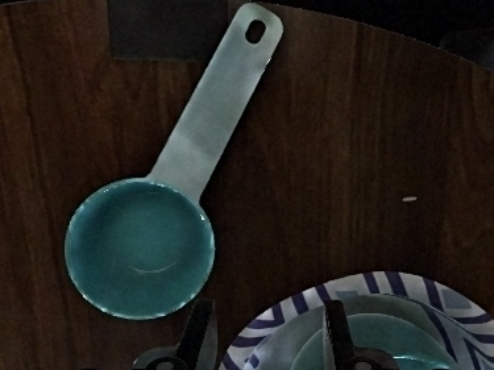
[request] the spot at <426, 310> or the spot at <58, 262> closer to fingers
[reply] spot at <426, 310>
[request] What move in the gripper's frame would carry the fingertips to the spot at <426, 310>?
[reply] Right: 7.7 centimeters / down: 2.8 centimeters / forward: 6.2 centimeters.
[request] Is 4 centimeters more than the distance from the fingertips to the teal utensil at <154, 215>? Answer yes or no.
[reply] No.
